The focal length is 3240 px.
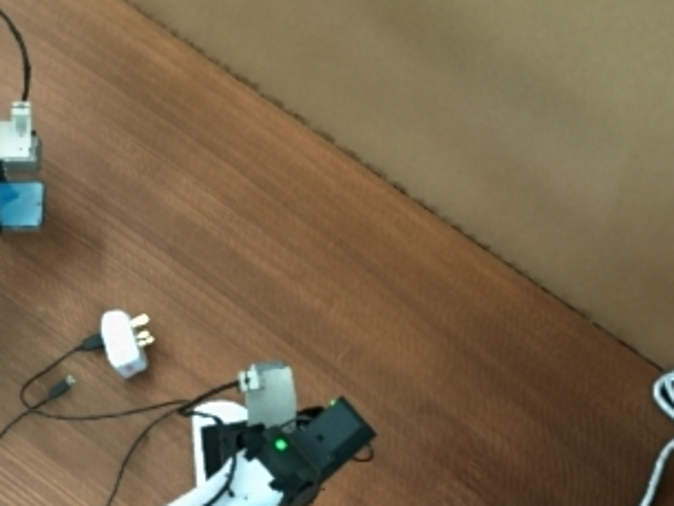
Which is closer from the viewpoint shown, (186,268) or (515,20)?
(515,20)

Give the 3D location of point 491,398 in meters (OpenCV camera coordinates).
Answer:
(0.178, 0.168, 3.712)

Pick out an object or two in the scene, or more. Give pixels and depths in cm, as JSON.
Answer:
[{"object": "white charger adapter", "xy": [118, 325], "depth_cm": 365.8}]

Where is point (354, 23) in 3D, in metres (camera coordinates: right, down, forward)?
(0.019, -0.252, 3.556)

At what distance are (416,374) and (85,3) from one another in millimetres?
604

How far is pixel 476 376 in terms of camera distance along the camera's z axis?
3721mm

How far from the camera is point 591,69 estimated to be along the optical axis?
129.95 inches

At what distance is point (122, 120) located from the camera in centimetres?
380.8

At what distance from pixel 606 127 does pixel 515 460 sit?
486 mm

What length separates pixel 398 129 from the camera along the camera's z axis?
3702 millimetres

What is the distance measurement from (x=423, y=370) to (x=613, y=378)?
0.725 feet

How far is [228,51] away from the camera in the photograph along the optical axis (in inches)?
150.65

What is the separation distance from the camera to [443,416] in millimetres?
3699

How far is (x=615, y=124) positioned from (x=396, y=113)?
1.253 ft

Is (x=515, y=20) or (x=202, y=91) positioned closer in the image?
(x=515, y=20)

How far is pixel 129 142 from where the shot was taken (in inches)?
149.51

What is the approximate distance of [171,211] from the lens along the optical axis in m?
3.769
